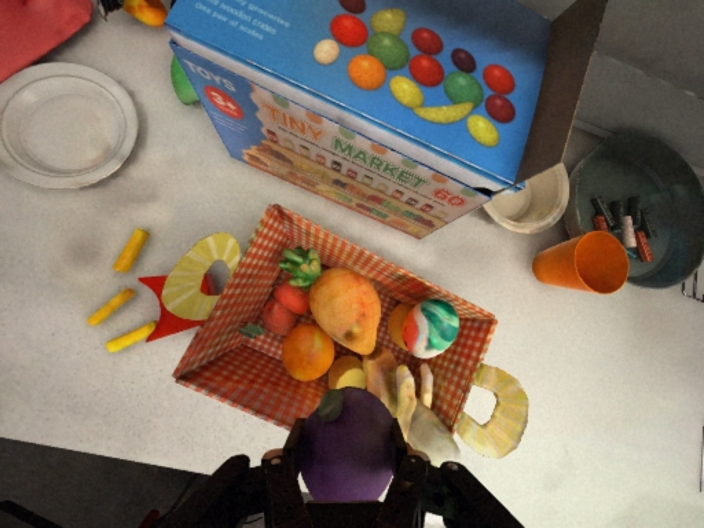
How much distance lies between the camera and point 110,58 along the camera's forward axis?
331 mm

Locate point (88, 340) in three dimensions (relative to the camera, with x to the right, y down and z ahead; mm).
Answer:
(-306, 89, 294)

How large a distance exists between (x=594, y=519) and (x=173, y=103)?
0.818 m

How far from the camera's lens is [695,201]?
1.353ft

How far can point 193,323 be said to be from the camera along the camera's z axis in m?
0.287

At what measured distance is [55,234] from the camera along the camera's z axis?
0.986 feet

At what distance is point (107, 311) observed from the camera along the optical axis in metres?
0.289

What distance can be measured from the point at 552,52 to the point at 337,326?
309 mm

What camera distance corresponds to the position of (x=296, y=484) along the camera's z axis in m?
0.107

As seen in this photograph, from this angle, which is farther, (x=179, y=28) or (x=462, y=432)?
(x=462, y=432)

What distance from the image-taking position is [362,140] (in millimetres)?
203

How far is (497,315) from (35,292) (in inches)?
23.02

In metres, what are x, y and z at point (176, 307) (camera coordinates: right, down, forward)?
(-0.147, 0.036, 0.211)

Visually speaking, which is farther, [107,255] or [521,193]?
[521,193]

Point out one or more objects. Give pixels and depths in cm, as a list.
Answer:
- light grey plate (54, 121): 31.1 cm
- purple toy vegetable (362, 424): 15.1 cm
- orange toy fruit (334, 288): 25.1 cm
- orange cup (601, 250): 34.3 cm

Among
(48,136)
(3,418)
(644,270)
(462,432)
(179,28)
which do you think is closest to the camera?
(179,28)

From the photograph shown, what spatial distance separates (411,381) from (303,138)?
0.254 m

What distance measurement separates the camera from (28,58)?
299 mm
